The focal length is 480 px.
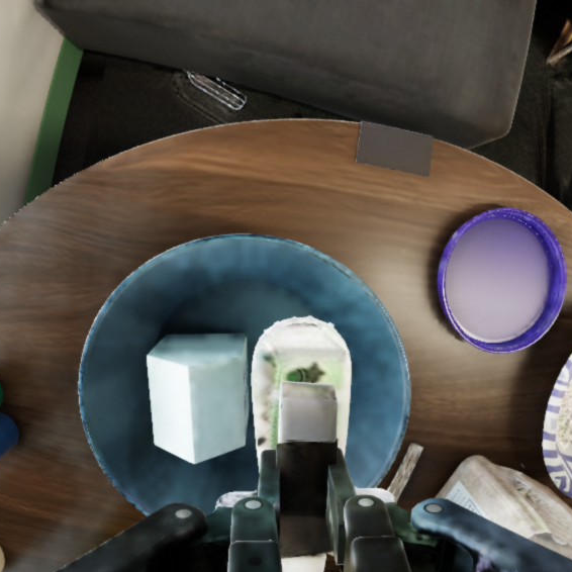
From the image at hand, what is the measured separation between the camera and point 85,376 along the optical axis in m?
0.234

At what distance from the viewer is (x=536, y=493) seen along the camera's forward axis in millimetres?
271

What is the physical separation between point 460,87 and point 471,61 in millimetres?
75

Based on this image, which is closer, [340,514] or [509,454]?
[340,514]

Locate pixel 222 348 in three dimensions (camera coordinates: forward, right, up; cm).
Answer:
(25.5, -3.4, -3.3)

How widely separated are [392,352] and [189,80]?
1.282m

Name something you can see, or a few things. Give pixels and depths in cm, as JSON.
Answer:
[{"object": "toy carton", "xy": [183, 369], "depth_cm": 22.0}]

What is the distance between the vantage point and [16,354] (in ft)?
0.963

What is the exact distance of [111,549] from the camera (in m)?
0.098

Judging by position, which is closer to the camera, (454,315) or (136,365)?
(136,365)

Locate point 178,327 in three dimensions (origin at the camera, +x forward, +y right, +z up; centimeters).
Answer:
(29.2, -6.6, -2.6)

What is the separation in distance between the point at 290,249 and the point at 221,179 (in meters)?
0.083

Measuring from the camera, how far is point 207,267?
0.260 metres

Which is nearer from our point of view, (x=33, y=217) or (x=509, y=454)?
(x=33, y=217)

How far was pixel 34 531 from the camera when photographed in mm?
309

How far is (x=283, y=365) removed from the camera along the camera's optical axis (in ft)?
0.597

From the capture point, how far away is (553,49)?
52.92 inches

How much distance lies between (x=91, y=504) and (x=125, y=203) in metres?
0.216
